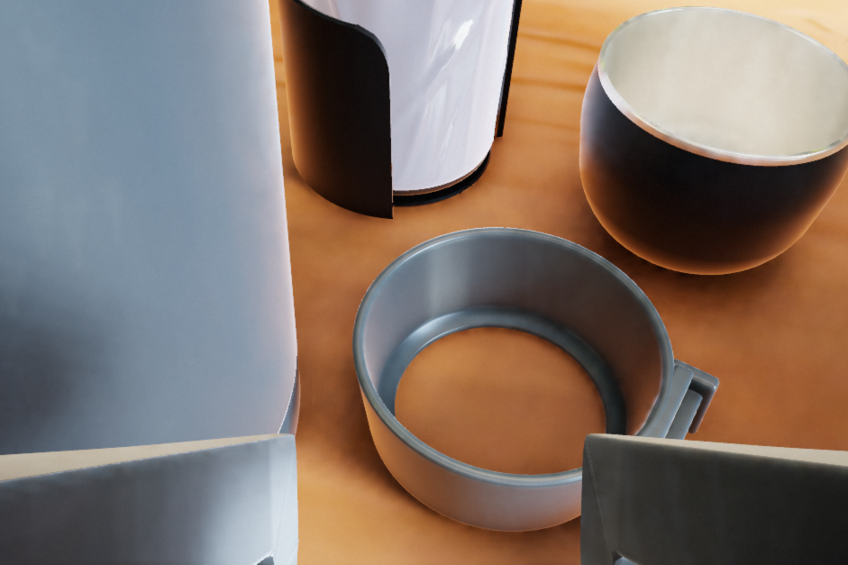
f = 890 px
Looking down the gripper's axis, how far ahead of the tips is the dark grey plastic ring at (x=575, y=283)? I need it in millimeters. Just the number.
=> 146
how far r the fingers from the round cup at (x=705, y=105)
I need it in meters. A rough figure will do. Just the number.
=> 0.23
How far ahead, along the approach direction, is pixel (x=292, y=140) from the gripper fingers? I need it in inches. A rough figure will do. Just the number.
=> 8
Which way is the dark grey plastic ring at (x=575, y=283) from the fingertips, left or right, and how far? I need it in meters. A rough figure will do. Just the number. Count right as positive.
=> +0.04
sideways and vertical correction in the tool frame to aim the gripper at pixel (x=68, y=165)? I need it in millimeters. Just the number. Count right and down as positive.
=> (-45, -33)
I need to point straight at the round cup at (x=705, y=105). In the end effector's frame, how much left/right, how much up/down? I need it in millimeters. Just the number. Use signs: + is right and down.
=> (+93, -33)
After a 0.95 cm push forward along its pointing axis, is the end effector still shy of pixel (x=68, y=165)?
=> Yes.
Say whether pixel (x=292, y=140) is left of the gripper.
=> Yes.
